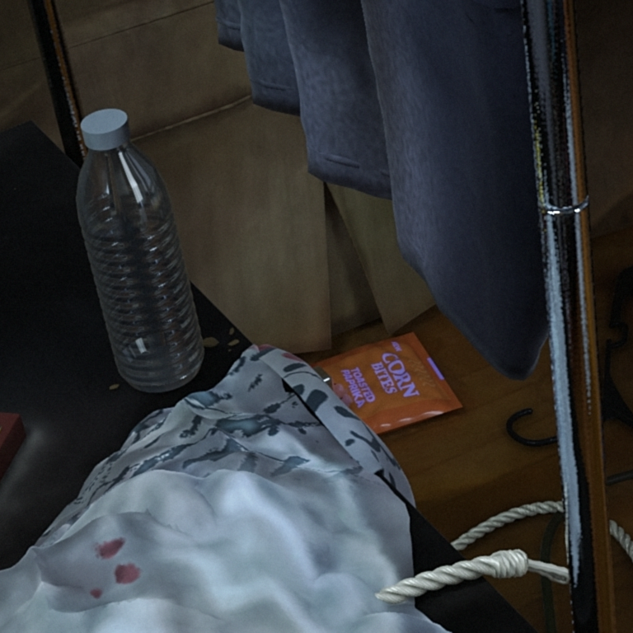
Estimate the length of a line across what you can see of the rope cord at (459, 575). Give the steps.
True span ≈ 9.2 cm
Opposite edges: (398, 583), (553, 565)
Span in the image = sqrt((553 - 398)^2 + (583 - 565)^2) = 156 px
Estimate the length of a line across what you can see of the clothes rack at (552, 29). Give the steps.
True span ≈ 2.3 cm
Opposite edges: (547, 318), (596, 314)
Span in the image = sqrt((596 - 547)^2 + (318 - 314)^2) = 49 px
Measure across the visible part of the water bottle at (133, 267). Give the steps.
True span ≈ 6.0 cm
Opposite edges: (94, 277), (183, 256)
Span in the image = sqrt((183 - 94)^2 + (277 - 256)^2) = 91 px
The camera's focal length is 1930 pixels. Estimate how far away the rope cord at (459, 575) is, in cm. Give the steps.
Distance from the camera = focal length * true span / span in the image = 1930 * 9.2 / 156 = 113.8 cm
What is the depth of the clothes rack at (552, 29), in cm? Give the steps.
Distance from the camera = focal length * true span / span in the image = 1930 * 2.3 / 49 = 90.6 cm
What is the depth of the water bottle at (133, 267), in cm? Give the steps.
Distance from the camera = focal length * true span / span in the image = 1930 * 6.0 / 91 = 127.3 cm
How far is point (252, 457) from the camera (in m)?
1.15
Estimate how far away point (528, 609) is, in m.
1.70
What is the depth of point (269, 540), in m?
1.08
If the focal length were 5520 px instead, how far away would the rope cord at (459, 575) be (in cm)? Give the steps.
Distance from the camera = focal length * true span / span in the image = 5520 * 9.2 / 156 = 325.5 cm
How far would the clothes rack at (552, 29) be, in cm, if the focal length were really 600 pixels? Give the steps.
Distance from the camera = focal length * true span / span in the image = 600 * 2.3 / 49 = 28.2 cm
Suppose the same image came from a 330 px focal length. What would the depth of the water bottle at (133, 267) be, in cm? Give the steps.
Distance from the camera = focal length * true span / span in the image = 330 * 6.0 / 91 = 21.8 cm
